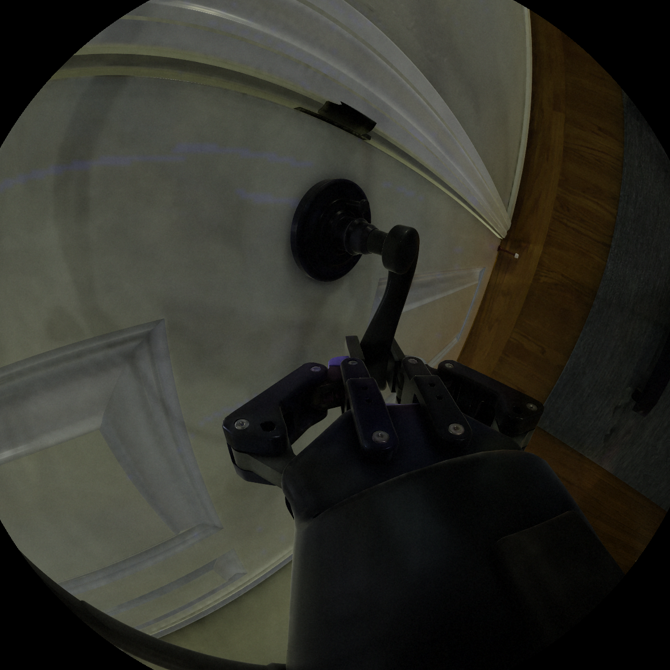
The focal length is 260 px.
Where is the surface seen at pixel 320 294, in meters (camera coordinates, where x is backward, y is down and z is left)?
(-0.172, -0.027, 0.010)

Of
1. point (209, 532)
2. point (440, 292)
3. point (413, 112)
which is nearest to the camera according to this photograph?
point (413, 112)

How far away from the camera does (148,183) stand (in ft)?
0.221

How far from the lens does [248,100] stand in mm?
75

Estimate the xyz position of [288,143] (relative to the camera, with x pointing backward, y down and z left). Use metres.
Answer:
(-0.101, -0.092, 0.022)

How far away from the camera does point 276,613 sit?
1.290 feet

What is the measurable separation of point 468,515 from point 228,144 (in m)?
0.134

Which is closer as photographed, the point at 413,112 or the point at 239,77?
the point at 239,77

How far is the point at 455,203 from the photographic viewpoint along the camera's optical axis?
287mm

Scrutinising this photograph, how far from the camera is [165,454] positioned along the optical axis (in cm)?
13.6

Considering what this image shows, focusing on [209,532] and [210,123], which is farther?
[209,532]

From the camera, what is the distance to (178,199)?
0.080 metres

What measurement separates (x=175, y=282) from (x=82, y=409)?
7.9 cm

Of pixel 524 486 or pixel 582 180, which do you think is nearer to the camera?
pixel 524 486

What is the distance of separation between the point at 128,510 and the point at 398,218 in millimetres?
308

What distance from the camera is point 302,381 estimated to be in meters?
0.110

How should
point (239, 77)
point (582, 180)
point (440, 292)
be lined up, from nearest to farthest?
point (239, 77)
point (440, 292)
point (582, 180)

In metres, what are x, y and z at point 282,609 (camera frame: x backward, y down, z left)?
(-0.406, 0.727, 0.134)

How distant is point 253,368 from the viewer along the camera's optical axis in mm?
155

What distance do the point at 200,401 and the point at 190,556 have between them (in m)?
0.241

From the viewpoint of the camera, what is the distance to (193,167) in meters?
0.077

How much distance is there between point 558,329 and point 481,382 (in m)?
0.946
